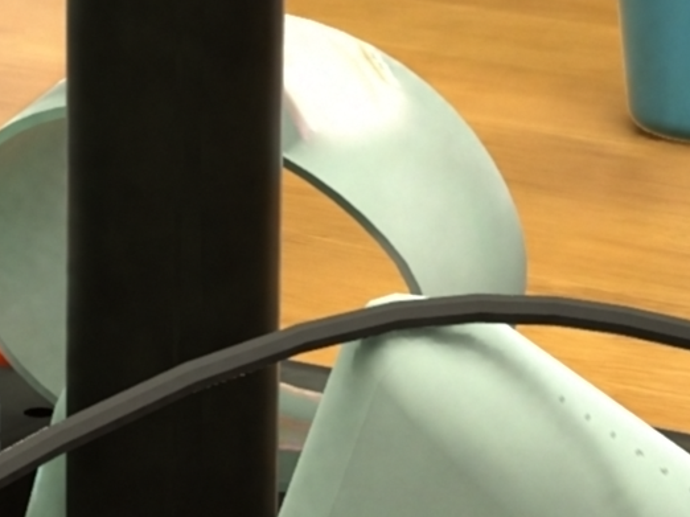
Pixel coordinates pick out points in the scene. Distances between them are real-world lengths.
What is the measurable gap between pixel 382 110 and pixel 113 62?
0.061 metres

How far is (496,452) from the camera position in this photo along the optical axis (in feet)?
1.681

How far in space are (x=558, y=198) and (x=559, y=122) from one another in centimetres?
10.0

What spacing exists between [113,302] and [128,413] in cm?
9.1

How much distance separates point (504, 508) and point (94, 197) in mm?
96

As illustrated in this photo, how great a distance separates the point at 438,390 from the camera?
1.668 feet

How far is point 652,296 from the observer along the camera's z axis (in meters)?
1.011

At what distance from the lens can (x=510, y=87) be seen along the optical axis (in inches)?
49.34

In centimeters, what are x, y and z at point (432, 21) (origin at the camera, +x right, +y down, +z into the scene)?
(3.3, -8.8, 135.6)

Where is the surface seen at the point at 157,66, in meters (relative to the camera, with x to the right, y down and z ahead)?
(-0.029, -0.030, 0.563)

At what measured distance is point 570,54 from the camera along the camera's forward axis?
1305 millimetres

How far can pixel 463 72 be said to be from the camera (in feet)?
4.185

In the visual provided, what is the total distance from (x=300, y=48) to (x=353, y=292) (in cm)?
39.5

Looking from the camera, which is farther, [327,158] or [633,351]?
[633,351]

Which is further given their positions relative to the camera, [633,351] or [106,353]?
[633,351]

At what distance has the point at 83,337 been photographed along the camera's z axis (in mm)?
582

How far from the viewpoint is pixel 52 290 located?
2.197ft

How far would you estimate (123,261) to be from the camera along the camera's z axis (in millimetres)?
573

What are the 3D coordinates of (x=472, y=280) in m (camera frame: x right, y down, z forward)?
(0.021, 0.004, 0.613)

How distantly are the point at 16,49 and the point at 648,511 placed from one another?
2.591 feet
